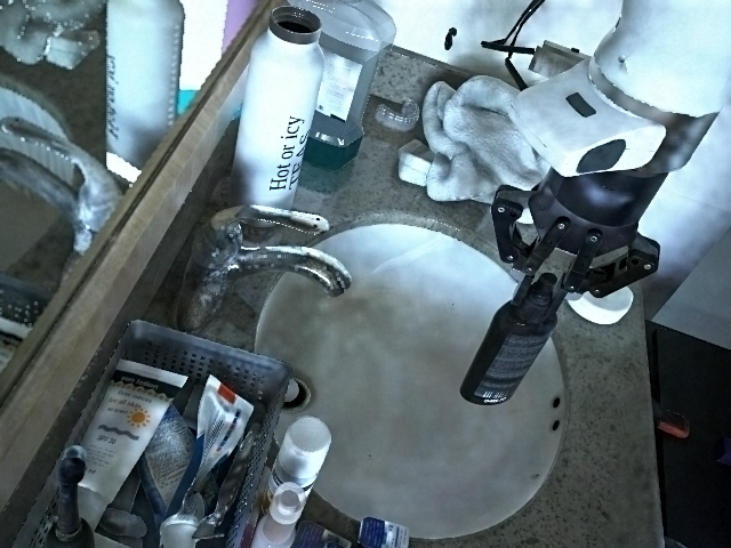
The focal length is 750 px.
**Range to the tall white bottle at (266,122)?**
75.5 cm.

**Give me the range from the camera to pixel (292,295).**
93.5 cm.

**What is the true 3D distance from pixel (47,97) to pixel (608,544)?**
61.0 cm.

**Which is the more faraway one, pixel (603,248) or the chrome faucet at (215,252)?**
The chrome faucet at (215,252).

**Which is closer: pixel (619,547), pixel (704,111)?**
Pixel (704,111).

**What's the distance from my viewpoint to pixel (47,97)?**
41.8 cm.

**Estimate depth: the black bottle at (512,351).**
66.3 cm.

